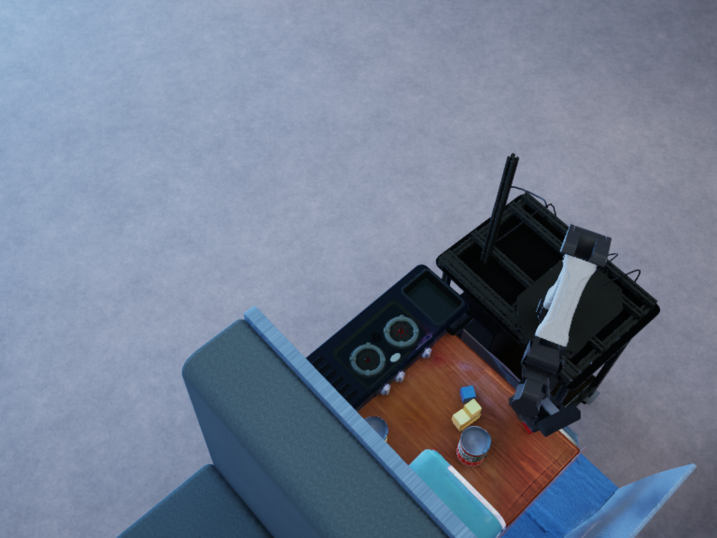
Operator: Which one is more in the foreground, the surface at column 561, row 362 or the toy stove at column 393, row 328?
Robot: The surface at column 561, row 362.
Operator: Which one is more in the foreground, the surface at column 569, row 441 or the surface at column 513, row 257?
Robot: The surface at column 569, row 441.
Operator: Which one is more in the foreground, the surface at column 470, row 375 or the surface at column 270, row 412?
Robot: The surface at column 270, row 412.
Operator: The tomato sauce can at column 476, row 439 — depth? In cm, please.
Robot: 173cm.
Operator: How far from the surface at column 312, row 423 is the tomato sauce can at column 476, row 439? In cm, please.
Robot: 43cm.
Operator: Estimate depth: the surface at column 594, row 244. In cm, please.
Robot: 162cm.
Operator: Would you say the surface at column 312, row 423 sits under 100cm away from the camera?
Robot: No.
